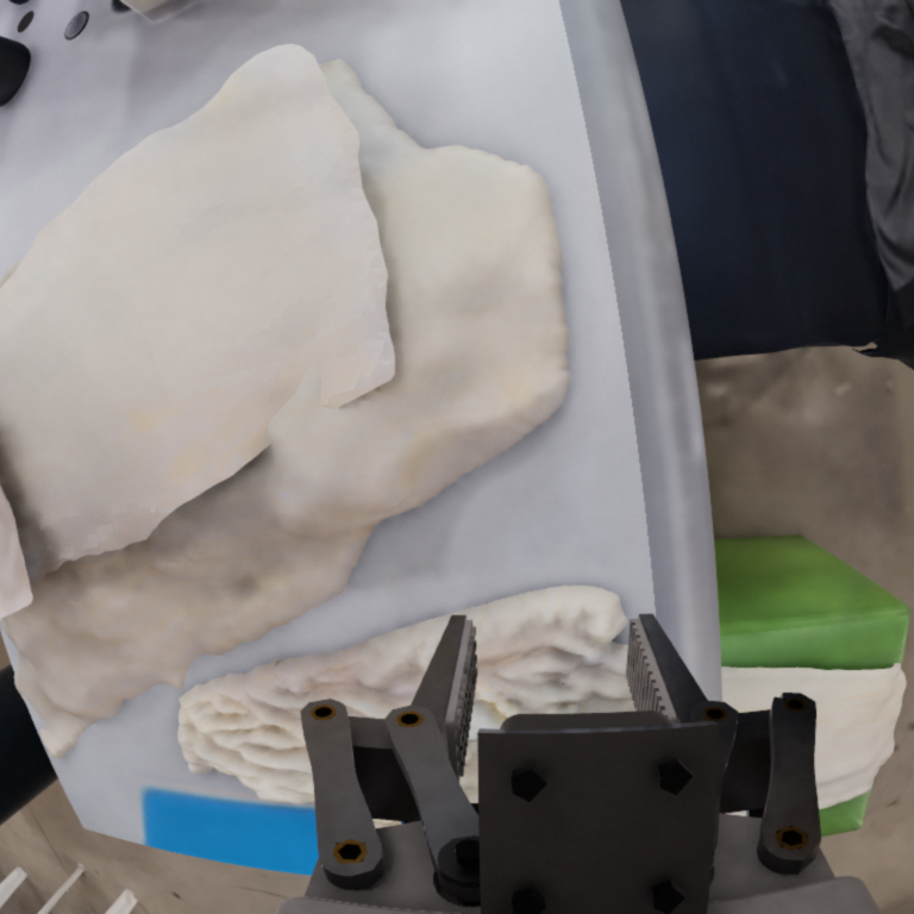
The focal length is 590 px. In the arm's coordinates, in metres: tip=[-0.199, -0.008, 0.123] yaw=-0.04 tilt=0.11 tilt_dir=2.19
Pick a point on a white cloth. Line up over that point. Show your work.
White cloth: pixel (124, 376)
Where the gripper would land: (558, 555)
Offset right in the picture ~ -0.194 m
Offset up in the picture ~ 0.092 m
Picture right, in the arm's axes = (cos(yaw), sin(yaw)) = (cos(-0.04), sin(-0.04)) = (0.999, -0.040)
Picture up, in the arm's axes = (-sin(yaw), cos(yaw)) = (0.040, 0.999)
Move = offset right * picture right + offset up * picture up = -0.194 * (0.999, -0.040) + 0.092 * (0.040, 0.999) = (-0.190, 0.100) m
Goal = tip + move = (-0.199, -0.008) + (-0.190, 0.100) = (-0.389, 0.092) m
Length of the move = sqrt((-0.190)**2 + 0.100**2) = 0.215 m
Lined up before moving (within 0.02 m)? 0.215 >= 0.02, so no
